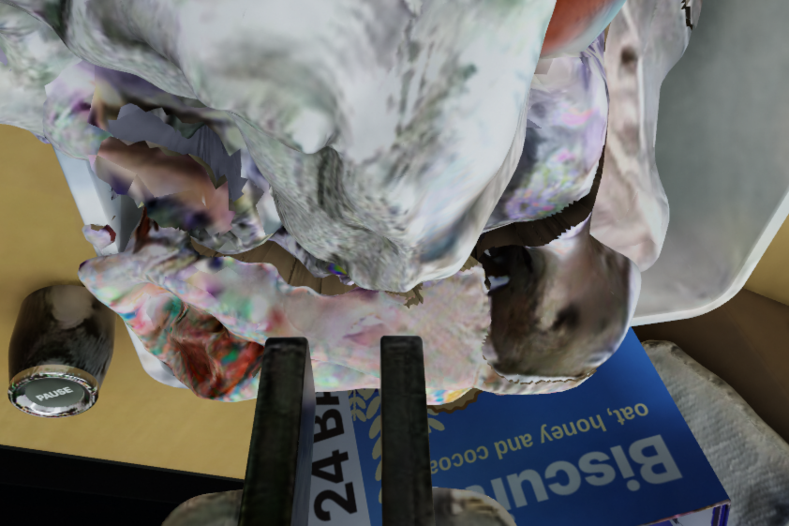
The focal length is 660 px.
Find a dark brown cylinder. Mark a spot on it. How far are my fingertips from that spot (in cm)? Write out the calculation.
Where the fingertips would meet: pixel (349, 368), depth ≈ 11.8 cm
Dark brown cylinder: pixel (69, 369), depth ≈ 42.8 cm
Ahead = object depth − fingertip depth = 42.8 − 11.8 = 31.0 cm
Right of the fingertips ≈ -19.8 cm
Down from the fingertips ≈ 6.8 cm
Distance = √(ahead² + right² + down²) = √(31.0² + (-19.8)² + 6.8²) = 37.4 cm
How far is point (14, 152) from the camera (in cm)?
38.7
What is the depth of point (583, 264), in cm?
22.7
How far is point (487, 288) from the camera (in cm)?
24.6
